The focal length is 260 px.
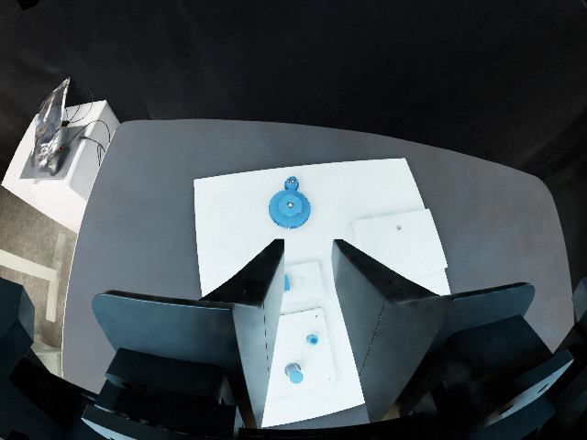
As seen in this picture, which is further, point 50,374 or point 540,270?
point 540,270

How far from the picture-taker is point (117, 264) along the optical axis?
0.330 metres

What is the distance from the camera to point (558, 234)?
458mm

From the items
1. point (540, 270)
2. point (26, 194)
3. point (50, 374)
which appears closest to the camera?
point (50, 374)

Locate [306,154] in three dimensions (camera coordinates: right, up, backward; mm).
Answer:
(23, 114, -434)

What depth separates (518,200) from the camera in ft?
1.545

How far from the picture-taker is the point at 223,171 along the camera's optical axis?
1.329ft

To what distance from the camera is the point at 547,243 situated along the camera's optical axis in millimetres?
439

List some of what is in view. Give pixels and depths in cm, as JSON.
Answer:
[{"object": "computer mouse", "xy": [63, 150], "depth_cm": 60.7}, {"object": "table", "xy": [61, 240], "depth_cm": 109.7}, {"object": "foil bag", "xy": [49, 139], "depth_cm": 58.4}]

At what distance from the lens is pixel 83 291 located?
30.5 cm

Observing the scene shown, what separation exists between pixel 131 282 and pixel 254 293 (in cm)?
36.0

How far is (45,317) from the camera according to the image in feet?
3.071

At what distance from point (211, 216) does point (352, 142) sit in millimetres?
286

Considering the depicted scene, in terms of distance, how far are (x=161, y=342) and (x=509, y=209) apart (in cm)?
68.1

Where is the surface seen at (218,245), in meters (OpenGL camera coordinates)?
(-0.107, -0.036, -0.354)

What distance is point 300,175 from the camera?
40.9cm

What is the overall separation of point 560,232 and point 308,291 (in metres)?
0.792

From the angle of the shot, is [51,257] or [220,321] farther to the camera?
[51,257]
